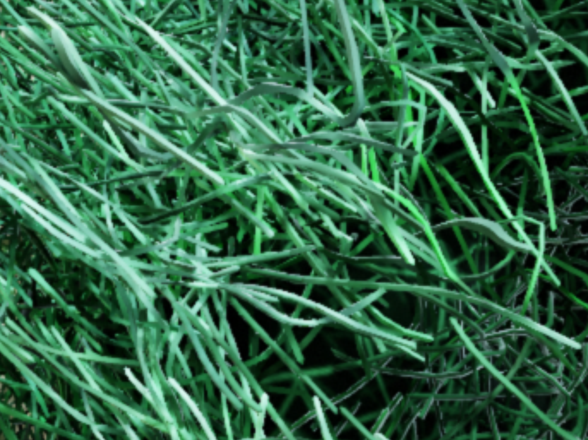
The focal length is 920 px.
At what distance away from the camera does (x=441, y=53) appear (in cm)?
32.4

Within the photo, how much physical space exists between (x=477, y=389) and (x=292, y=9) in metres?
0.131

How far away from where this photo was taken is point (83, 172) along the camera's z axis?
25.6cm

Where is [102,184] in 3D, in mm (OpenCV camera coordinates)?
(-52, -10, 247)

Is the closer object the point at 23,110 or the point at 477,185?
the point at 23,110

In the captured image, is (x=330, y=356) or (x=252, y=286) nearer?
(x=252, y=286)

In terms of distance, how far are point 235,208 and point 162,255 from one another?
2.4 cm

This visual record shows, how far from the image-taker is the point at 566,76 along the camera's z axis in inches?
12.30

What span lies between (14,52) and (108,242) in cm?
6.7

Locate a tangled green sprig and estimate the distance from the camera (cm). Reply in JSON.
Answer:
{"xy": [252, 295], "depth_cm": 22.8}

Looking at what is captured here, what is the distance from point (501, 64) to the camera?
10.76 inches

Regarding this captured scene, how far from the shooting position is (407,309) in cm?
28.8

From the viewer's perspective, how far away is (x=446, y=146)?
1.028ft

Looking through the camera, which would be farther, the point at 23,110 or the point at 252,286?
the point at 23,110

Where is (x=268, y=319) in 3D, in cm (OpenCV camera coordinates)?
(-0.7, 2.9, 26.7)

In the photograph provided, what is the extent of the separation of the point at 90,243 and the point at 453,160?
0.141 metres

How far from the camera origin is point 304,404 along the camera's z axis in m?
0.275

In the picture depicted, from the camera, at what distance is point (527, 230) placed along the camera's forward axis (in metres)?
0.336
